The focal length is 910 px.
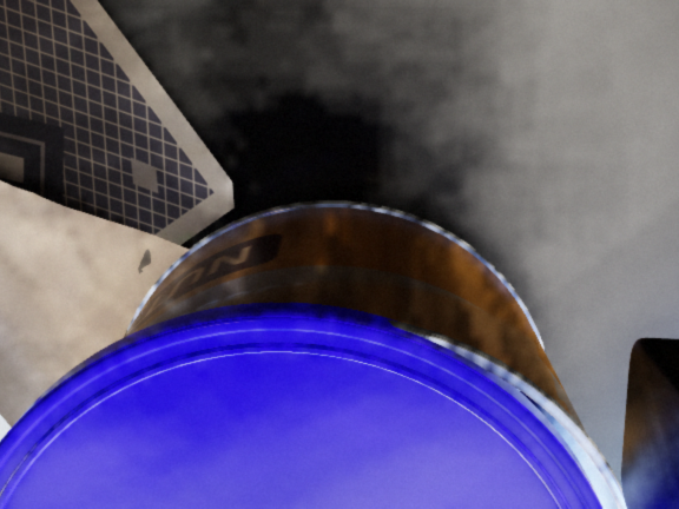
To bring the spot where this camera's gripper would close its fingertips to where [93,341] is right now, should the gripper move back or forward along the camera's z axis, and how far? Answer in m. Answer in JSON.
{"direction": "forward", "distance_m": 0.050}

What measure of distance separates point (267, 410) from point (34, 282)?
80 millimetres

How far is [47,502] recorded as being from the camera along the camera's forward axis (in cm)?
11.1

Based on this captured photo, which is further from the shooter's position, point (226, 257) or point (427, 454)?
point (226, 257)

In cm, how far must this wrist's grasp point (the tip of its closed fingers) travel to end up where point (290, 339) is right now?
1.8

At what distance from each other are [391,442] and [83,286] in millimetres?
83

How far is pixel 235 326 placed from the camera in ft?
0.345

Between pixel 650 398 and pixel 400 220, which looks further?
pixel 400 220

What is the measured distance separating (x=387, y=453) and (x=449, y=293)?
30 mm

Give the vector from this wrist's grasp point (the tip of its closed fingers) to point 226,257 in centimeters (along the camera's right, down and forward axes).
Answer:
(-1.0, -1.4, 2.3)

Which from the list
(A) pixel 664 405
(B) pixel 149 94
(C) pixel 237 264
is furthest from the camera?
(B) pixel 149 94

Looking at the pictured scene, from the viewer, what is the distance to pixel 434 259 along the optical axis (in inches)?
5.72

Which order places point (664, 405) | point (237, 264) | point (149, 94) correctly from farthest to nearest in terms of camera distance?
point (149, 94)
point (237, 264)
point (664, 405)

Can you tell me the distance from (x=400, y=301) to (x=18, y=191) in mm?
80

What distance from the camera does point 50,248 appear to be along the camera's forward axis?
0.167m

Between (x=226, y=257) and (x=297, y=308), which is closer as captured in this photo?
(x=297, y=308)

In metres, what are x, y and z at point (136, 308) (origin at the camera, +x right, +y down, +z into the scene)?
(-0.038, 0.010, 0.171)

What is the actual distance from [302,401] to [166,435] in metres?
0.017

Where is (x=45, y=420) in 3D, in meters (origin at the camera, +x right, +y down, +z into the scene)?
(-0.035, 0.020, 0.109)

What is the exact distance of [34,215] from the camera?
0.540 feet

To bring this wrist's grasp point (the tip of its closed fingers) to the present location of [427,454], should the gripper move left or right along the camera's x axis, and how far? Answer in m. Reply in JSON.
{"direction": "right", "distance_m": 0.019}

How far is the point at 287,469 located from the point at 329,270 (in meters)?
0.031

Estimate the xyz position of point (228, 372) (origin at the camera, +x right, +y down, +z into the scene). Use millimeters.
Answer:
(-13, 14, 107)

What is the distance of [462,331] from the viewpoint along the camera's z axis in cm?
11.7

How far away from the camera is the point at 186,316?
0.110 metres

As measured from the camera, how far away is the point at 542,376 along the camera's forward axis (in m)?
0.123

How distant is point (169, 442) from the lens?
109 mm
